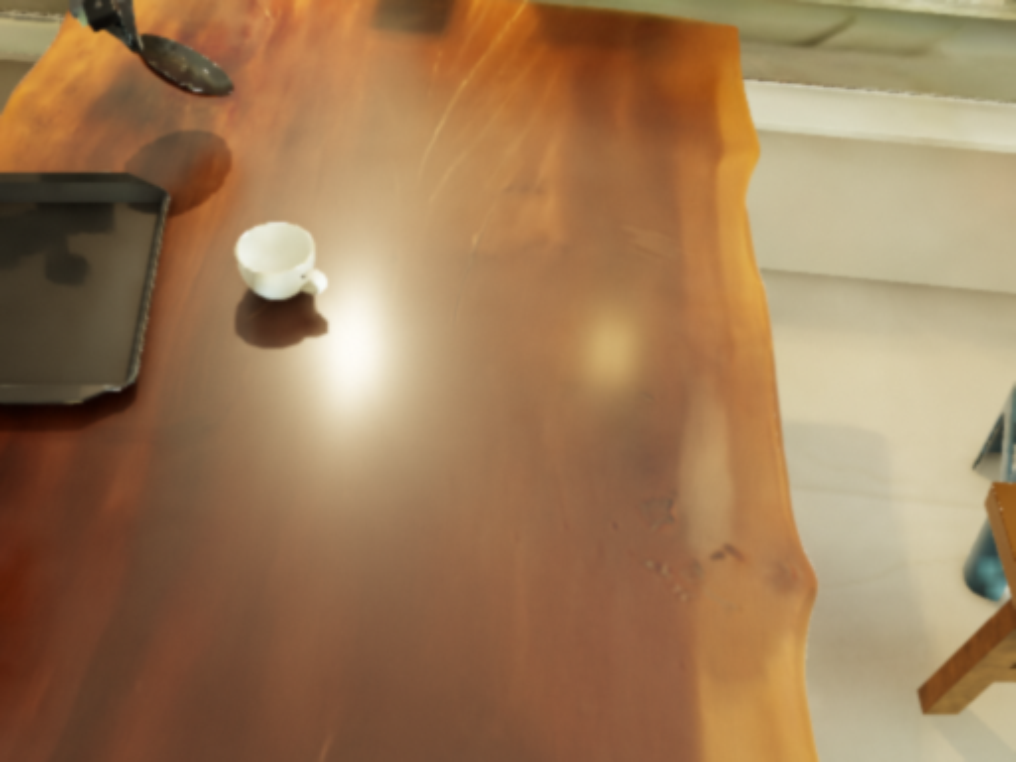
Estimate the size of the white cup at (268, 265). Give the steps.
Actual size ≈ 10.3 cm
Edges: (242, 275), (315, 250)
Apparent size = sqrt((315 - 242)^2 + (275 - 250)^2) = 77 px
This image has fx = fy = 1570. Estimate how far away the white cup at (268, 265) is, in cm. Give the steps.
Distance from the camera = focal length * actual size / apparent size = 1570 * 10.3 / 77 = 210.0 cm
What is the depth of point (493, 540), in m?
1.802
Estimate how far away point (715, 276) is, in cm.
213.5
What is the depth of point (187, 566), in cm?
175.9
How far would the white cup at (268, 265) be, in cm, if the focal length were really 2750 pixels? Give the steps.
Distance from the camera = focal length * actual size / apparent size = 2750 * 10.3 / 77 = 367.9 cm
